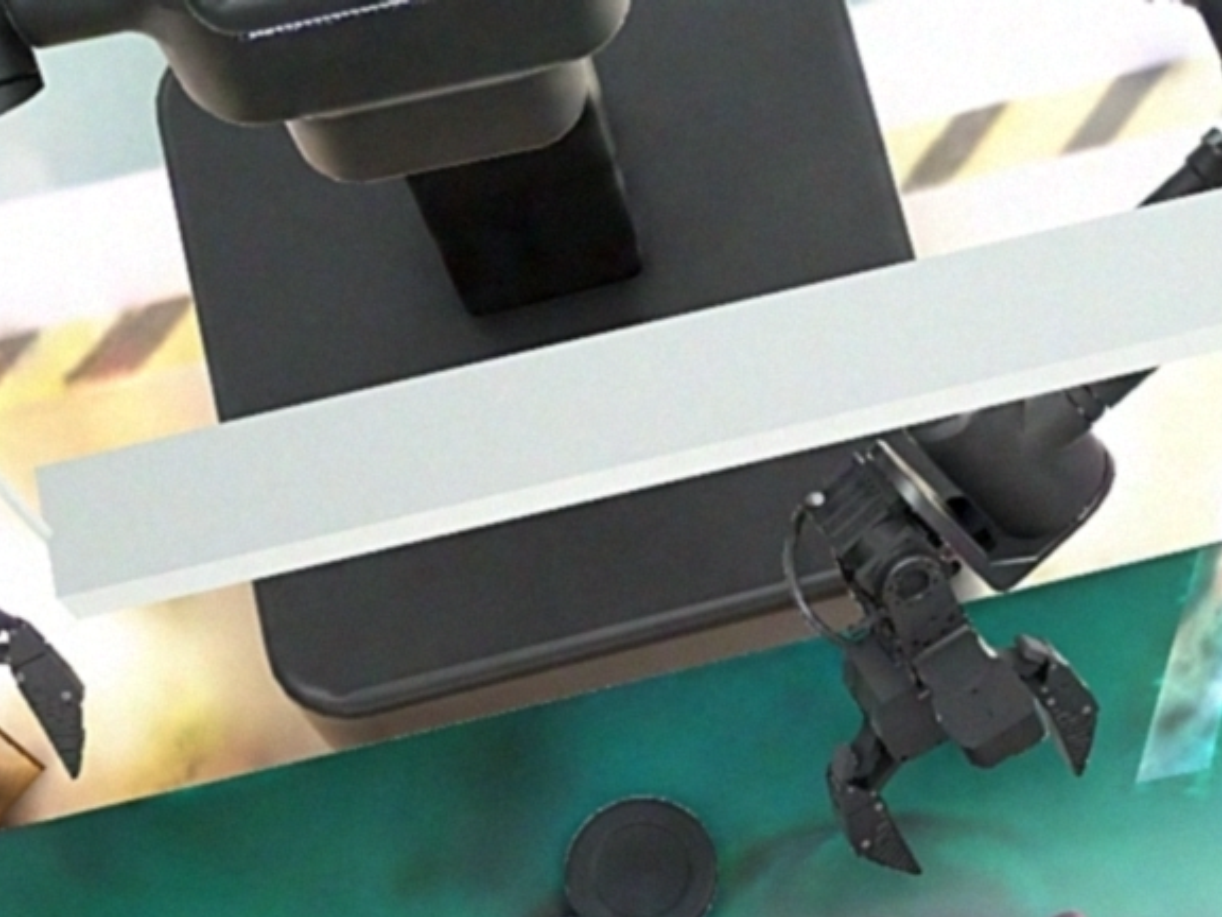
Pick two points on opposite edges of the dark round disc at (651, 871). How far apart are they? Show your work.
True size ≈ 9.5 cm
Endpoints: (575, 836), (712, 899)
Apparent size = √((712 - 575)² + (899 - 836)²) = 151 px
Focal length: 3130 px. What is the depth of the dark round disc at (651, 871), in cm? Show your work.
Distance = focal length · true size / apparent size = 3130 · 9.5 / 151 = 196.9 cm
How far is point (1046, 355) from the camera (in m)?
1.092
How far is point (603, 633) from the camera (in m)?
2.444
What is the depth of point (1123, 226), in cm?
110.3
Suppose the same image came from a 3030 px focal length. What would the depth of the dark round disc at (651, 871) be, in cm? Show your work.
Distance = focal length · true size / apparent size = 3030 · 9.5 / 151 = 190.6 cm
